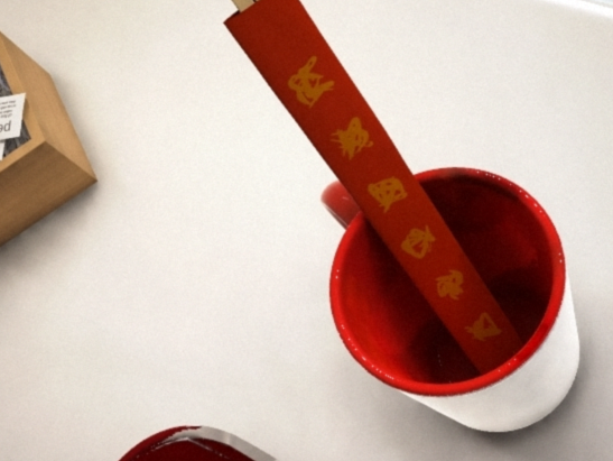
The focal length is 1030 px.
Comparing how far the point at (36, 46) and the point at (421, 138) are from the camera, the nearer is the point at (421, 138).
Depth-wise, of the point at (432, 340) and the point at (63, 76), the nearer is the point at (432, 340).
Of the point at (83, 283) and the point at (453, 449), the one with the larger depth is the point at (83, 283).
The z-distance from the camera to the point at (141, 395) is 543 mm.
